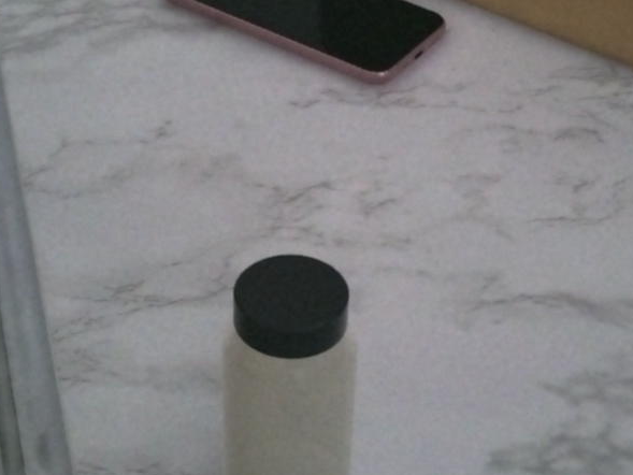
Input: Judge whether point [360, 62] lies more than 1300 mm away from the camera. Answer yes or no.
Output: No.
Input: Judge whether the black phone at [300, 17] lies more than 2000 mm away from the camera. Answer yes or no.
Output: No.
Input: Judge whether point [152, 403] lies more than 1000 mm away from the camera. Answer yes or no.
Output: No.
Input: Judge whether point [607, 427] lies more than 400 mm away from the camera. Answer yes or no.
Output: Yes.
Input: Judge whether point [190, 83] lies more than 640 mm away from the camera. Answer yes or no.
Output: Yes.
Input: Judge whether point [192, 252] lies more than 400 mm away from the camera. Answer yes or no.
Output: Yes.
